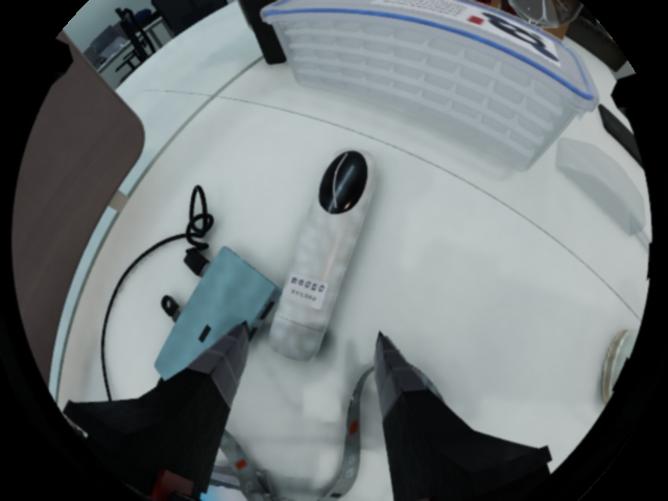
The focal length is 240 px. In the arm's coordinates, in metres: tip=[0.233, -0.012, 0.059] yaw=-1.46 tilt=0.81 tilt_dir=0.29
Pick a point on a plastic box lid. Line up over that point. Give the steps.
Plastic box lid: pixel (476, 19)
Spot straight below the gripper: (330, 333)
Offset right in the image: about 0.113 m
Offset up in the image: about 0.209 m
Image right, in the arm's axes = (cos(yaw), sin(yaw)) = (cos(-1.46), sin(-1.46)) = (0.111, -0.994)
Image up, in the arm's axes = (-sin(yaw), cos(yaw)) = (0.994, 0.111)
Move = offset right * image right + offset up * image up = 0.113 * (0.111, -0.994) + 0.209 * (0.994, 0.111) = (0.220, -0.089) m
Target = tip + move = (0.233, -0.012) + (0.220, -0.089) = (0.453, -0.101) m
Distance to move = sqrt(0.220^2 + (-0.089)^2) = 0.237 m
Lined up to begin with (within 0.02 m)? 0.237 >= 0.02, so no
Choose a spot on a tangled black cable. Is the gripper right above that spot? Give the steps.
Tangled black cable: pixel (207, 215)
Spot straight below the gripper: (330, 333)
Offset right in the image: about -0.108 m
Offset up in the image: about 0.081 m
Image right, in the arm's axes = (cos(yaw), sin(yaw)) = (cos(-1.46), sin(-1.46)) = (0.111, -0.994)
Image up, in the arm's axes = (-sin(yaw), cos(yaw)) = (0.994, 0.111)
Move = offset right * image right + offset up * image up = -0.108 * (0.111, -0.994) + 0.081 * (0.994, 0.111) = (0.069, 0.116) m
Target = tip + move = (0.233, -0.012) + (0.069, 0.116) = (0.302, 0.104) m
Distance to move = sqrt(0.069^2 + 0.116^2) = 0.135 m
Lined up (within 0.02 m)? 0.135 >= 0.02, so no
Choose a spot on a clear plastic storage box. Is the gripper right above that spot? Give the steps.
Clear plastic storage box: pixel (410, 88)
Spot straight below the gripper: (330, 333)
Offset right in the image: about 0.061 m
Offset up in the image: about 0.191 m
Image right, in the arm's axes = (cos(yaw), sin(yaw)) = (cos(-1.46), sin(-1.46)) = (0.111, -0.994)
Image up, in the arm's axes = (-sin(yaw), cos(yaw)) = (0.994, 0.111)
Move = offset right * image right + offset up * image up = 0.061 * (0.111, -0.994) + 0.191 * (0.994, 0.111) = (0.197, -0.039) m
Target = tip + move = (0.233, -0.012) + (0.197, -0.039) = (0.430, -0.051) m
Distance to move = sqrt(0.197^2 + (-0.039)^2) = 0.201 m
Lined up (within 0.02 m)? 0.201 >= 0.02, so no
